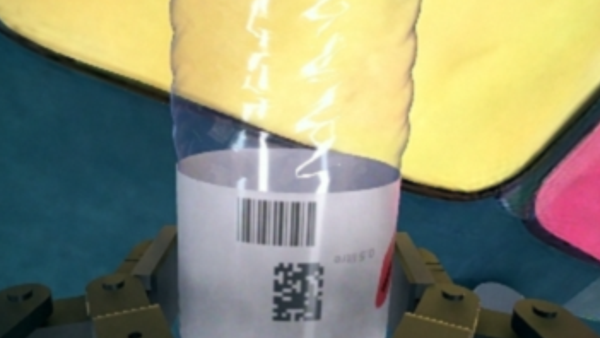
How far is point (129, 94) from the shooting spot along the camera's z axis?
244mm

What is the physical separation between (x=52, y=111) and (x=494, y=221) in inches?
10.40

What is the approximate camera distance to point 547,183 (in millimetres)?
297

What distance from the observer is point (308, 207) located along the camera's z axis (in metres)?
0.11

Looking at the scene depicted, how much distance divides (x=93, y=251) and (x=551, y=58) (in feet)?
0.92

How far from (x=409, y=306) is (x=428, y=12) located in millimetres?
149

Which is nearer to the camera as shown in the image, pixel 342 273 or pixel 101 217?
pixel 342 273

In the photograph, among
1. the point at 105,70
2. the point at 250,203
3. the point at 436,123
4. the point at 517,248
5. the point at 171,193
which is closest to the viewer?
the point at 250,203

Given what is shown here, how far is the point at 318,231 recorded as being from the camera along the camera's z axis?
0.11 m

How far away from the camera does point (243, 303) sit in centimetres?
11.2

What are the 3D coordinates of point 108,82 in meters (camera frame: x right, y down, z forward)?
(-0.091, -0.041, 0.237)

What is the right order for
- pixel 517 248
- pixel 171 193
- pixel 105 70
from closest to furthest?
pixel 105 70 < pixel 171 193 < pixel 517 248

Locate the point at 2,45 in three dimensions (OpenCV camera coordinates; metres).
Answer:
(-0.134, -0.056, 0.224)

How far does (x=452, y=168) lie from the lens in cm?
28.4

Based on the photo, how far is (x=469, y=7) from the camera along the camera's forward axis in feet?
0.74

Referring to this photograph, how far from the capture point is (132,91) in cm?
24.0

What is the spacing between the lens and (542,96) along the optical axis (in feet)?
0.85

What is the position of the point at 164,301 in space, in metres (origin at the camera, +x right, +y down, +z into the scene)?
(-0.035, 0.034, 0.127)

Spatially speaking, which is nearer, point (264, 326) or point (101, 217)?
point (264, 326)

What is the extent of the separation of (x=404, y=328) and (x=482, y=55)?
0.605 ft

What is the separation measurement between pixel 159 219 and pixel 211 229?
198 mm

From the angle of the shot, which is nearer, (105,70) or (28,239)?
(105,70)

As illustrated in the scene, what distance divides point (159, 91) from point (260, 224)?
154 mm
